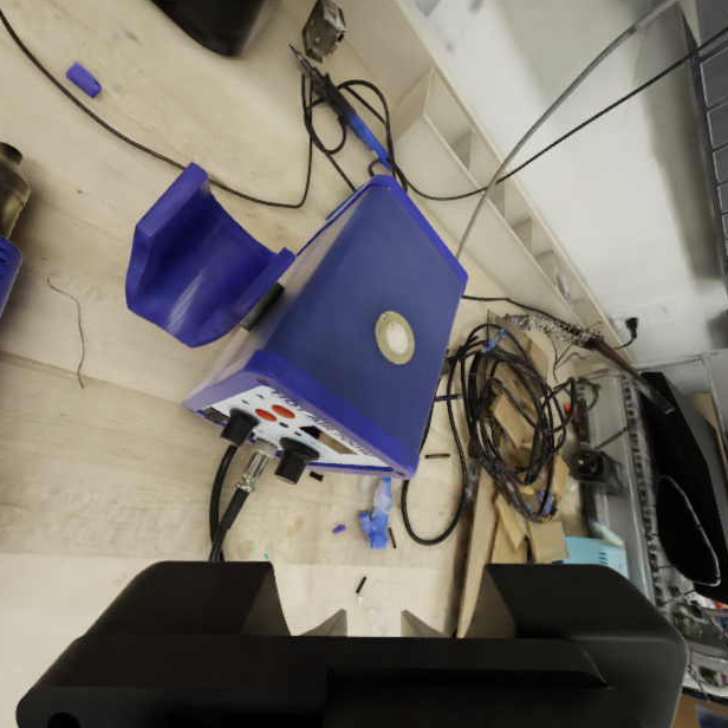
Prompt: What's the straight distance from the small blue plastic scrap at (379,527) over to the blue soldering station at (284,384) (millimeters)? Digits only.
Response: 234

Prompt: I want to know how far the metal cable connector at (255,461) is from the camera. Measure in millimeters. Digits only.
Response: 201

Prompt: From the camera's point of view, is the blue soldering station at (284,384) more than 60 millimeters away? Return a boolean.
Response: True

